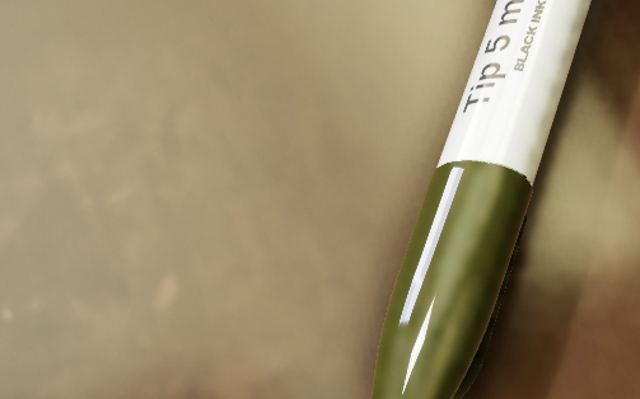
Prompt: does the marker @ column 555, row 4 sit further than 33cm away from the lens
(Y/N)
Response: Y

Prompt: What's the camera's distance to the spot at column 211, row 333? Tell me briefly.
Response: About 48.8cm from the camera.

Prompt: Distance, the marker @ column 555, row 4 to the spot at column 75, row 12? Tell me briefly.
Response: Close to 9.7cm.

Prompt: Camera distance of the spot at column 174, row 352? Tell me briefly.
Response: 48.6cm.

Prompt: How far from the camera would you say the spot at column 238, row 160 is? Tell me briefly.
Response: About 50.2cm.

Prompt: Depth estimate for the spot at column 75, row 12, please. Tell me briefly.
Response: Around 51.6cm.

